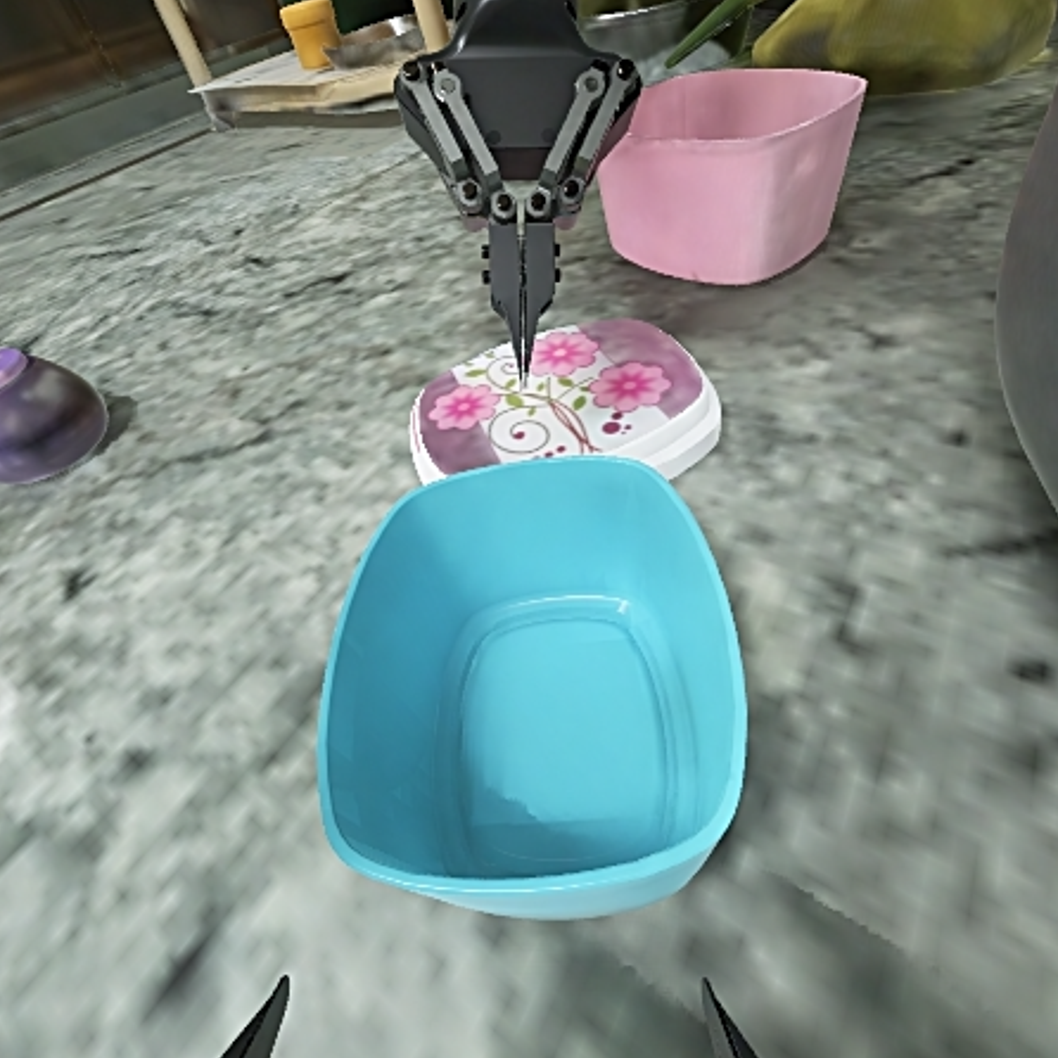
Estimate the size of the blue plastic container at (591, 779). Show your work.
Physical size ≈ 13.6 cm
Edge pixels: (531, 460), (531, 918)
Size in the image = 918 - 460 = 458 px
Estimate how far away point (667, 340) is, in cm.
34.9
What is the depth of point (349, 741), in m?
0.169
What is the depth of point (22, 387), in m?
0.393
